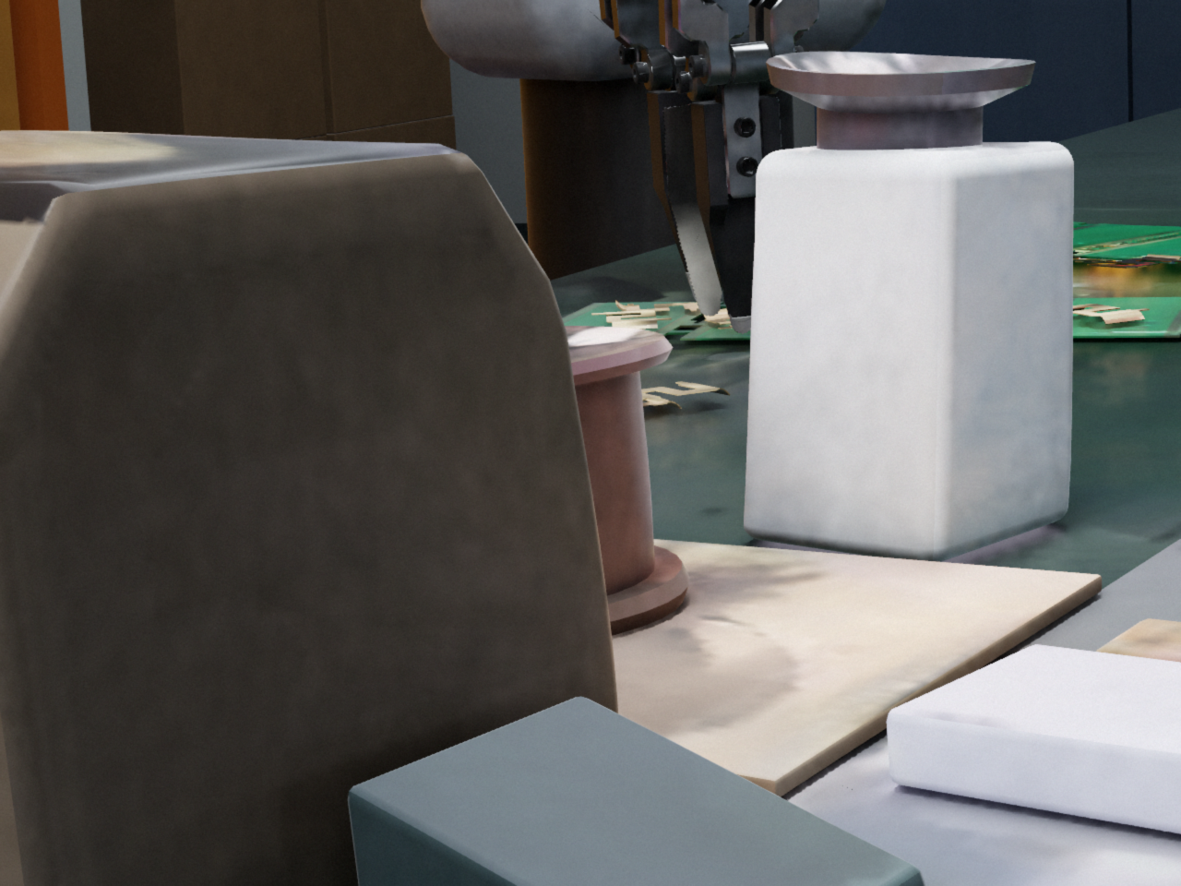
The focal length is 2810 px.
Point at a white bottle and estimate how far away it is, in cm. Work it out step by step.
Position in the image: (934, 311)
Opposite edges: (750, 346), (1072, 353)
Size in the image = √((1072 − 750)² + (353 − 346)²) = 322 px
Real size ≈ 6.3 cm
Distance from the camera = focal length × real size ÷ size in the image = 2810 × 6.3 ÷ 322 = 55.0 cm
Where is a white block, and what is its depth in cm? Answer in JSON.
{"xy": [984, 719], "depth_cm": 38.8}
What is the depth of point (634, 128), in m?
1.28
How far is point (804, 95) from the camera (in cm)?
52.8
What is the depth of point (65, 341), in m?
0.31
